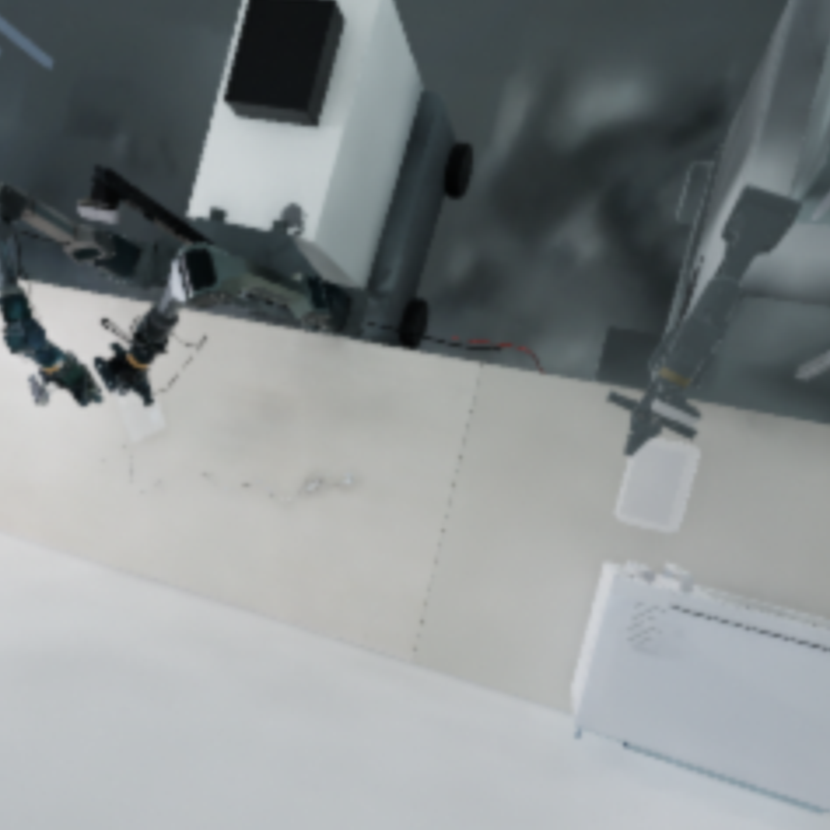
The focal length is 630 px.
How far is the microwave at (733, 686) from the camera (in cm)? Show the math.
Real size ~ 30.5 cm
Endpoints: (707, 773), (760, 602)
Size in pixels = sqrt((760 - 707)**2 + (773 - 602)**2) = 179 px
Depth = focal length * real size / size in pixels = 630 * 30.5 / 179 = 107.3 cm
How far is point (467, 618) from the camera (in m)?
1.406
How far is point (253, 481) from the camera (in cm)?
156.0
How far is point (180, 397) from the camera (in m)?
1.621
